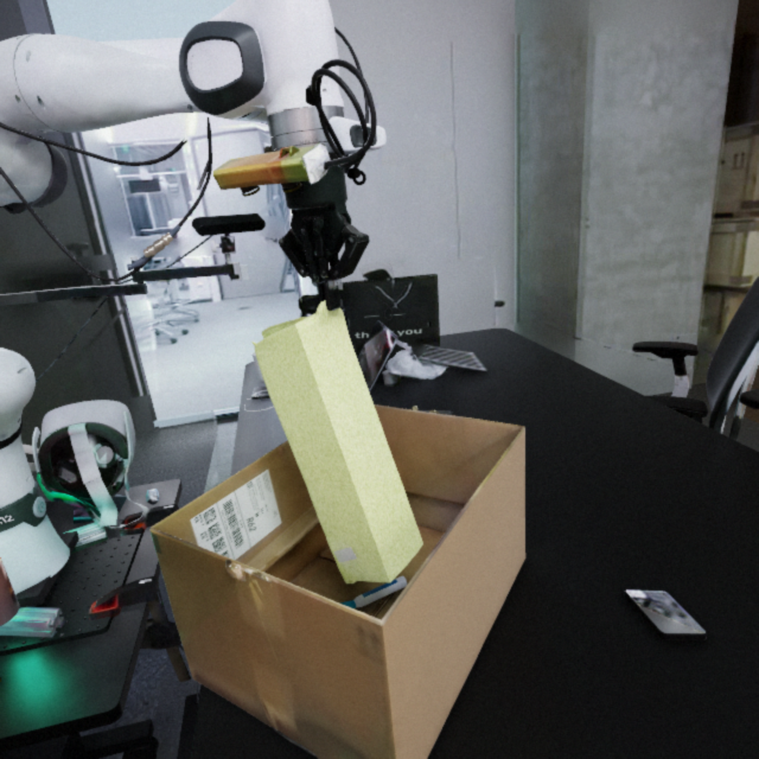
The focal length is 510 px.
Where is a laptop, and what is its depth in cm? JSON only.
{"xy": [372, 367], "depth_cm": 181.2}
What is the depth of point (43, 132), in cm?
68.9
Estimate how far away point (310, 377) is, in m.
0.648
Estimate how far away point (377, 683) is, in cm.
50.7
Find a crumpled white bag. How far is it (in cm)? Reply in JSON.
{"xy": [404, 358], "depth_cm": 184.1}
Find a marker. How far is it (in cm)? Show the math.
Location: (397, 585)
Edges: (355, 603), (406, 580)
Apparent size = sqrt((406 - 355)**2 + (603 - 580)**2) = 56 px
Physical size ~ 9.3 cm
Depth = focal length * physical size / apparent size = 510 * 9.3 / 56 = 84.7 cm
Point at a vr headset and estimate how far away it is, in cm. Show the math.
Location: (80, 467)
Edges: (77, 403), (97, 522)
Apparent size = sqrt((97 - 77)**2 + (522 - 403)**2) = 121 px
Physical size ~ 24.5 cm
Depth = focal length * physical size / apparent size = 510 * 24.5 / 121 = 103.3 cm
